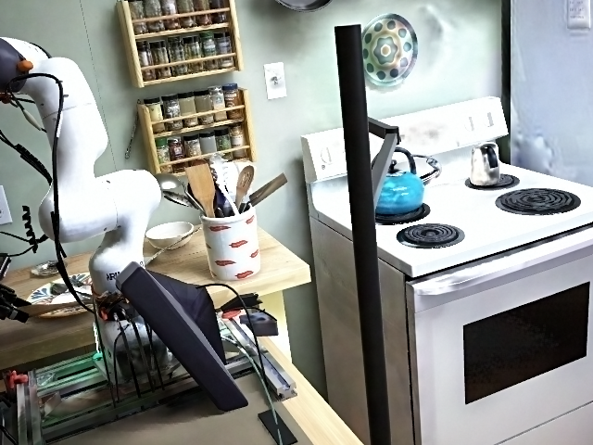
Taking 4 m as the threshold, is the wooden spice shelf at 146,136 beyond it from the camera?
no
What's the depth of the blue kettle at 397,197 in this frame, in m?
1.94
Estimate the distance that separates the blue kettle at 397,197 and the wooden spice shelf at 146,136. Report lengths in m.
0.77
